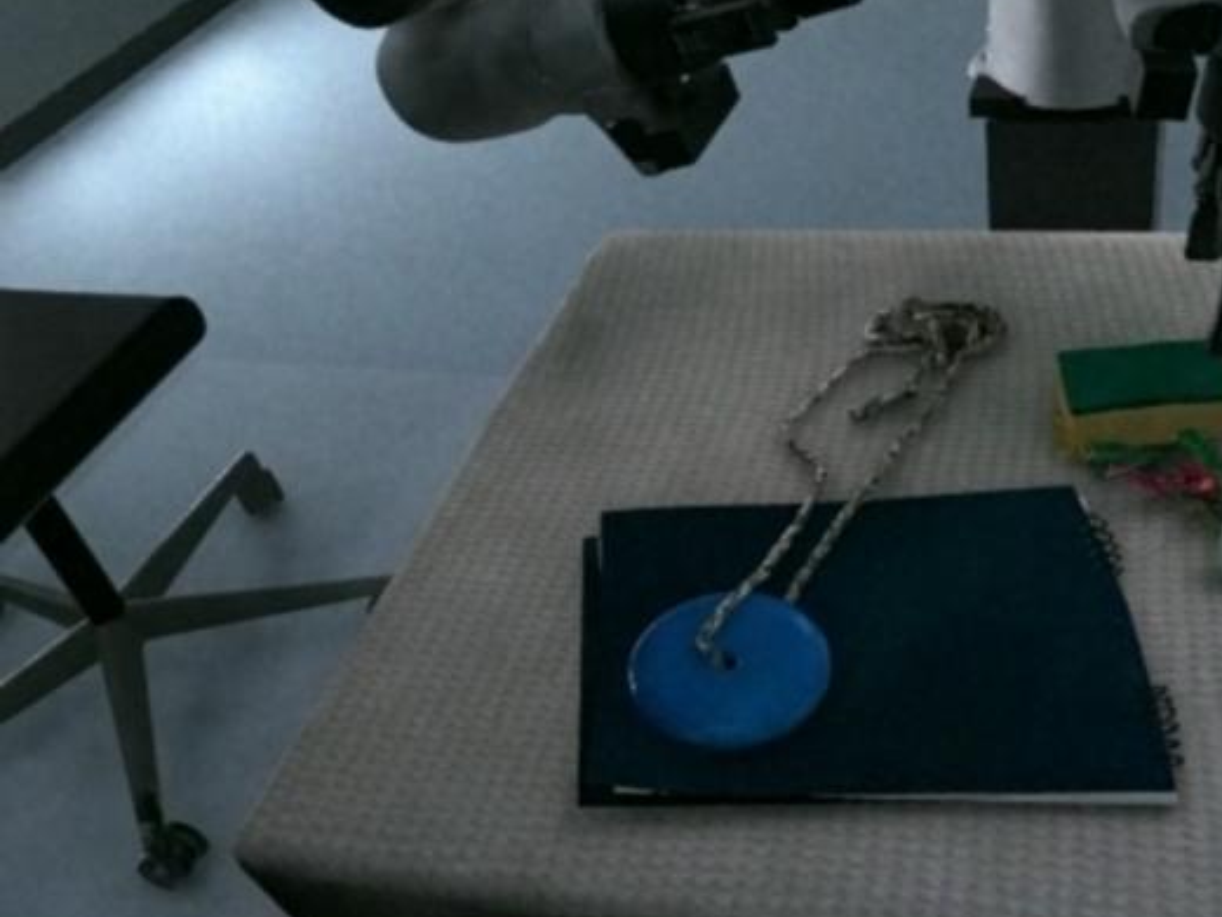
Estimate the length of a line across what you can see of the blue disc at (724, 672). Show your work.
Real size: about 10.2 cm
Edge pixels: (628, 672), (829, 672)
Size in the image = 829 - 628 = 201 px
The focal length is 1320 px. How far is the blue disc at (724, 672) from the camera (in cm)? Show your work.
Distance from the camera = focal length * real size / size in the image = 1320 * 10.2 / 201 = 67.0 cm
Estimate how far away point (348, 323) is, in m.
2.489
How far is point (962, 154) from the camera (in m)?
2.629
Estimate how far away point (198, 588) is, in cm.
197.4
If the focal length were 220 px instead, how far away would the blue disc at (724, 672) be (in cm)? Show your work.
Distance from the camera = focal length * real size / size in the image = 220 * 10.2 / 201 = 11.2 cm
